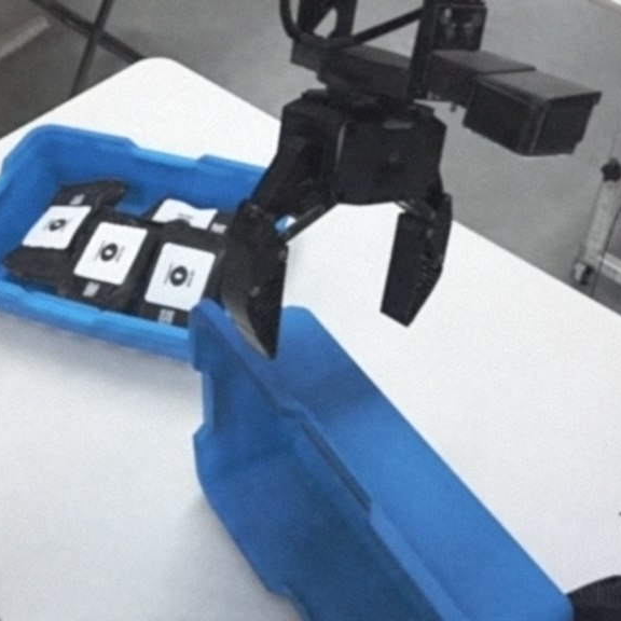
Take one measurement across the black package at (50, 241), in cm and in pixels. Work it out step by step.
Actual span ≈ 14.3 cm
Endpoints: (22, 278), (101, 177)
Span in the image = √((101 - 22)² + (278 - 177)²) = 128 px
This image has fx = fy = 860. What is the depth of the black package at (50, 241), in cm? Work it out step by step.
Distance = focal length · actual span / span in the image = 860 · 14.3 / 128 = 96.1 cm
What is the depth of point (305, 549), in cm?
68.5
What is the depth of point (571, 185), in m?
2.112
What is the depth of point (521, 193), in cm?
209.9
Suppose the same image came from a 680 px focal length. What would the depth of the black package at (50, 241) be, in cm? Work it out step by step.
Distance = focal length · actual span / span in the image = 680 · 14.3 / 128 = 76.0 cm
